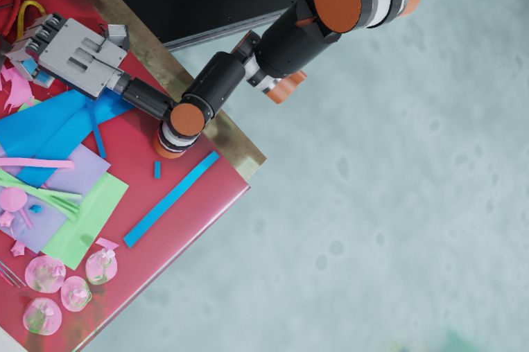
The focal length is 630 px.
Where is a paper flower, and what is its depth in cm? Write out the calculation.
Pixel: (75, 286)
Opposite edges: (63, 282), (85, 304)
Apparent span = √((85 - 63)² + (304 - 282)²) = 31 px
True span ≈ 5.7 cm
Depth = focal length × true span / apparent span = 630 × 5.7 / 31 = 115.8 cm
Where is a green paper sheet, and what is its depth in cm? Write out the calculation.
Pixel: (82, 236)
Opposite edges: (58, 259), (112, 175)
Apparent span = √((112 - 58)² + (259 - 175)²) = 100 px
True span ≈ 18.3 cm
Depth = focal length × true span / apparent span = 630 × 18.3 / 100 = 115.3 cm
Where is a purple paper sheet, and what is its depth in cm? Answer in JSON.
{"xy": [40, 231], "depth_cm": 114.6}
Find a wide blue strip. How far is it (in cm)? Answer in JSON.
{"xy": [82, 122], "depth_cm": 121.2}
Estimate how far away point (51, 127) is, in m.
1.185
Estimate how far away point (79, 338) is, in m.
1.148
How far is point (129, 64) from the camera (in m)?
1.286
